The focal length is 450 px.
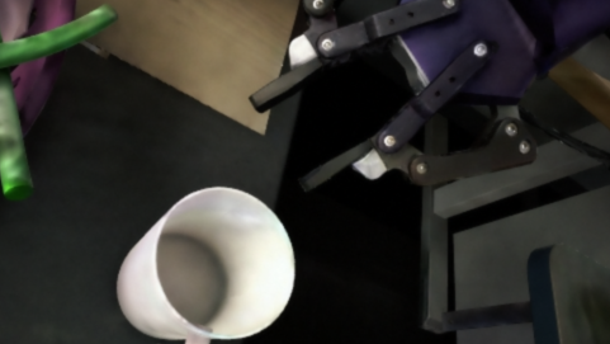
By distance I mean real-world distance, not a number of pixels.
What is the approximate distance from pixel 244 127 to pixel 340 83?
1.023 meters

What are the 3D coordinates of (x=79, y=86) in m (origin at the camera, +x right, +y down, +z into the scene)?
(-0.146, -0.055, 0.298)

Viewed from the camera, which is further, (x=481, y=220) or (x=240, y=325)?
(x=481, y=220)

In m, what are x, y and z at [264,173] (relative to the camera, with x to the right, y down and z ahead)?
(-0.031, 0.001, 0.357)

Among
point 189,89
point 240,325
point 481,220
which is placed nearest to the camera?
point 240,325

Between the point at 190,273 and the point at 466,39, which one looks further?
the point at 190,273

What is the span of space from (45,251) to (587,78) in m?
0.426

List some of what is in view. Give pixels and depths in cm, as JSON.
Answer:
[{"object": "white mug", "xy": [249, 276], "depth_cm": 27.6}]

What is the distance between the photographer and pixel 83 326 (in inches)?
10.02

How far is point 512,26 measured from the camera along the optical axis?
0.200 meters

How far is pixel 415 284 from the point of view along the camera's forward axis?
48.31 inches

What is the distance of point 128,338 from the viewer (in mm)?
265

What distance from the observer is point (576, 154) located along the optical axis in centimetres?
100.3

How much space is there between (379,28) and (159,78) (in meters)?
0.193

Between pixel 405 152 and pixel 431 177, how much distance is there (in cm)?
1.7

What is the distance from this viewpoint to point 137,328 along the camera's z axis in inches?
10.47

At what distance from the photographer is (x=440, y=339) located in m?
1.209

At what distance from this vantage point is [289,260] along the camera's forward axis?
0.245 m
